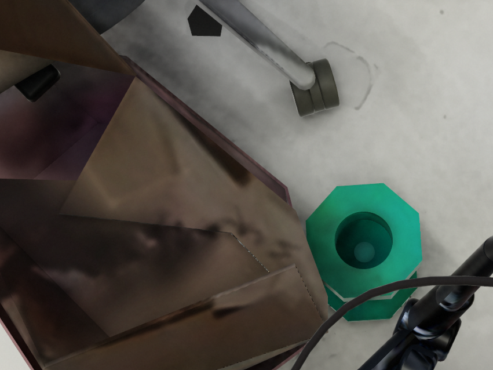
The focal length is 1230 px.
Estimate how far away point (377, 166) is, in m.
1.582
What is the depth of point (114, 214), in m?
1.039
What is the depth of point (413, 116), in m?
1.587
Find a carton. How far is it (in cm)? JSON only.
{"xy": [157, 327], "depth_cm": 95.2}
